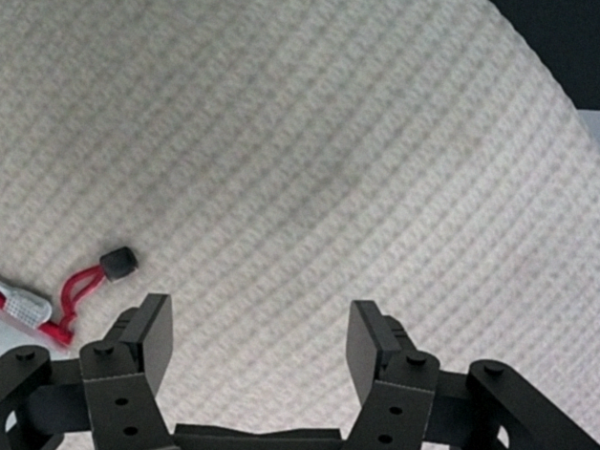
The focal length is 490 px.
**Question:** How far forward, along the gripper's axis, is the grey toothbrush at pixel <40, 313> from the tips of the jaws in inches?
**Answer:** 2.5 in.

**Question:** Determine if the end effector, advanced 1 in along its pointing direction, would still be short of pixel <323, 222>. Reply YES or NO.
**Answer:** YES.

**Question:** To line the hand up with pixel <323, 222>, how far left or right, and how far up or down in inches?
**Answer:** 1.1 in to the right / 0.6 in up.

